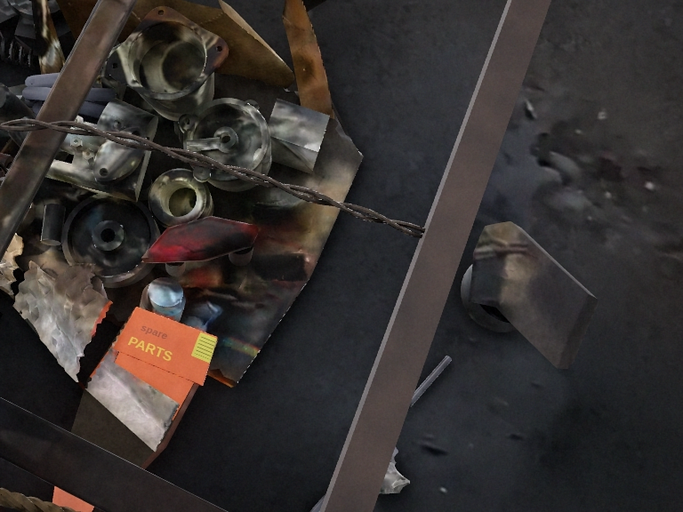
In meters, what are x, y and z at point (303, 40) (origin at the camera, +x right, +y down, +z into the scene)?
(-0.028, -0.161, 0.708)

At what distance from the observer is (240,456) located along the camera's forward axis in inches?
25.89

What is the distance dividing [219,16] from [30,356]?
0.907ft

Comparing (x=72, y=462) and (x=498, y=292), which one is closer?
(x=72, y=462)

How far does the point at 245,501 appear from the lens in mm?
649

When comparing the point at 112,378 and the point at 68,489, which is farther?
the point at 112,378

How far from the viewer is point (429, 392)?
0.69 m

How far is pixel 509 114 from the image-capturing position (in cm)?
51.0

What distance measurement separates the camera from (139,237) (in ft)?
2.18

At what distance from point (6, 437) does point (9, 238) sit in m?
0.10

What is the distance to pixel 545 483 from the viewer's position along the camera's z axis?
2.242 ft

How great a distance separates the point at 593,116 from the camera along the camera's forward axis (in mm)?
777

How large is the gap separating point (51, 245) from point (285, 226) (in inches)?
6.57

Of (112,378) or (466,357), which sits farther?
(466,357)

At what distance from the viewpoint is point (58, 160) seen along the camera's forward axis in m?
0.65

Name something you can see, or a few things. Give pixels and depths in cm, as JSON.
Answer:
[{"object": "twisted wire", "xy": [328, 202], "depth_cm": 47.6}, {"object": "red angular shard", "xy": [199, 236], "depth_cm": 64.6}, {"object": "orange packet", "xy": [132, 406], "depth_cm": 61.0}]

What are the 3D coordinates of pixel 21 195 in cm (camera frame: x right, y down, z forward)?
(-16.3, -3.1, 48.4)

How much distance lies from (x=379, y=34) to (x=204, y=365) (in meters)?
0.32
